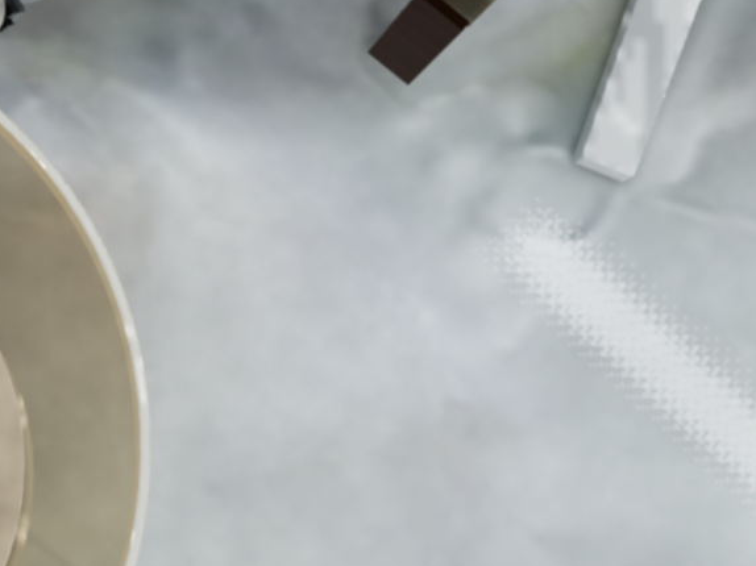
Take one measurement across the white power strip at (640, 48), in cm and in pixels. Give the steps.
Real size ≈ 6.9 cm
Edge pixels: (615, 39), (676, 62)
Apparent size = √((676 - 615)² + (62 - 39)²) = 65 px
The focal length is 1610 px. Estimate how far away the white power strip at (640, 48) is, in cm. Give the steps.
Distance = focal length · real size / apparent size = 1610 · 6.9 / 65 = 170.9 cm
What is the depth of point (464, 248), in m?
1.674
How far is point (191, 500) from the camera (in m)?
1.578
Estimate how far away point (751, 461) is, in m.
1.680
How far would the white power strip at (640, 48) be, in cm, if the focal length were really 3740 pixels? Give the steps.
Distance = focal length · real size / apparent size = 3740 · 6.9 / 65 = 397.0 cm
